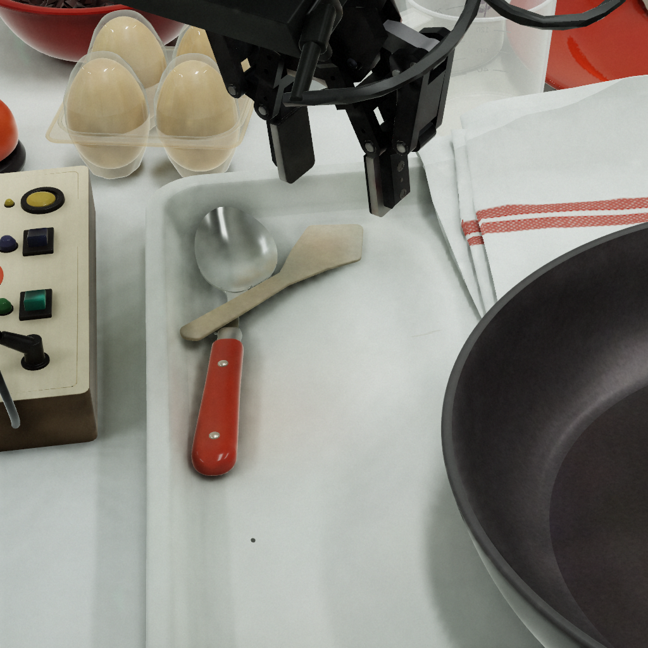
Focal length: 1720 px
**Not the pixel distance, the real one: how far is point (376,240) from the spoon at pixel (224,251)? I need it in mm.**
About 78 mm

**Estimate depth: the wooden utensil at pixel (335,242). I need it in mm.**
About 866 mm

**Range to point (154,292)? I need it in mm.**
About 805 mm

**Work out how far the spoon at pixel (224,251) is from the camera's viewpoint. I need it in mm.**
About 864 mm

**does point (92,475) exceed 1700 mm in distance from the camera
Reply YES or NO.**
NO

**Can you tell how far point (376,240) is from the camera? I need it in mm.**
About 872 mm

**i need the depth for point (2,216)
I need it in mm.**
About 864 mm

